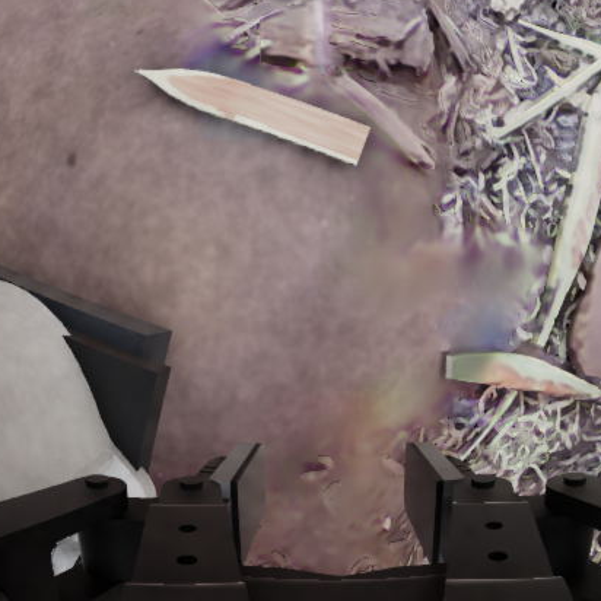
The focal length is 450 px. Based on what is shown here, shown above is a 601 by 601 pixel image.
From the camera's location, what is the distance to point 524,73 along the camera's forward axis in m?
0.330

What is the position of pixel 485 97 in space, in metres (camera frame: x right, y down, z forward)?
(0.148, -0.163, 0.317)

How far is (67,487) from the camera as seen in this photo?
0.248ft

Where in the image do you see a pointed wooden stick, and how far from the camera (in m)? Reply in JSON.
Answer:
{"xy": [225, 101], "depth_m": 0.241}

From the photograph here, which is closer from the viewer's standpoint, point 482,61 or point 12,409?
point 12,409

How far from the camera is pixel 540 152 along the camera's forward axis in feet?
1.030

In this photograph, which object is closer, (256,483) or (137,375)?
(256,483)

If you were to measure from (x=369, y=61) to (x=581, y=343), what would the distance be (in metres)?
0.249

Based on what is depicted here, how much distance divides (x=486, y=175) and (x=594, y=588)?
0.952 feet

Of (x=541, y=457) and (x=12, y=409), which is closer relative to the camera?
(x=12, y=409)

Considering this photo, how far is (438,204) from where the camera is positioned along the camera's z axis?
0.915 feet

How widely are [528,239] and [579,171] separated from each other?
0.261ft

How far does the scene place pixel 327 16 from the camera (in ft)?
0.803

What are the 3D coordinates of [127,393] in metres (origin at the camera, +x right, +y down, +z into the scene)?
(-0.072, 0.039, 0.177)

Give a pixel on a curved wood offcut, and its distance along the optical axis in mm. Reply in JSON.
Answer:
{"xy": [520, 365], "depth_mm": 284}

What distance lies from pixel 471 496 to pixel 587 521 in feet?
0.074

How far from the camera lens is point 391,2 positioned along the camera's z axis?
0.253 meters

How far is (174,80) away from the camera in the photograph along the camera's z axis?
24.1cm

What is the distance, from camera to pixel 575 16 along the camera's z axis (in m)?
0.333
